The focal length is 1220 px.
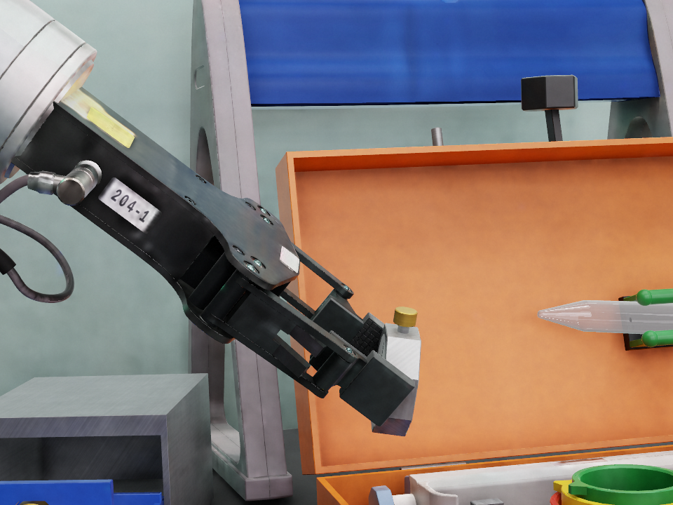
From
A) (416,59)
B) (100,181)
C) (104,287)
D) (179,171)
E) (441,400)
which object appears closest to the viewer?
(100,181)

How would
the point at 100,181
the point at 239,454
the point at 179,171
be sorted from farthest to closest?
the point at 239,454, the point at 179,171, the point at 100,181

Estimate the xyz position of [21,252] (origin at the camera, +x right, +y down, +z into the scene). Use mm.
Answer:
(-194, 0, 745)

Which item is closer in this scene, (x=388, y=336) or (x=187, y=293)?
(x=187, y=293)

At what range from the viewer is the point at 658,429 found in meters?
0.593

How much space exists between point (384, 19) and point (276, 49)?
68mm

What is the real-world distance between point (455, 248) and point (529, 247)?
0.038 metres

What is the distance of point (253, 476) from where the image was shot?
61.4 cm

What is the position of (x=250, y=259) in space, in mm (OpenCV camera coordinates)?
(-27, 2, 388)

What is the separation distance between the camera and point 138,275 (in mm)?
771

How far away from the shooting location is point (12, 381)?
0.749 metres

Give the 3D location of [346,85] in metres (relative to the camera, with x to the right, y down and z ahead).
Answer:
(0.006, -0.093, 0.682)

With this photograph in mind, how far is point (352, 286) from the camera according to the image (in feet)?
1.881

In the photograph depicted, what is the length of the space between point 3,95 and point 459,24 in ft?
1.266

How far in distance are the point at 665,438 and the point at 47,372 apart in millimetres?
382

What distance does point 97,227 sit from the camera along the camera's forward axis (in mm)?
760

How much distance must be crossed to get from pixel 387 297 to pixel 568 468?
0.393 ft

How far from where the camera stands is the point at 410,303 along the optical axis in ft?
1.896

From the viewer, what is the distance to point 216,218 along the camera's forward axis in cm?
40.1

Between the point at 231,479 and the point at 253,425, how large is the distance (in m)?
0.039

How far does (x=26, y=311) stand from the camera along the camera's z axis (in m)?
0.749

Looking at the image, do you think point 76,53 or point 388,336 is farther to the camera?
point 388,336

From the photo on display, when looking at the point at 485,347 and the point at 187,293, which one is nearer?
the point at 187,293
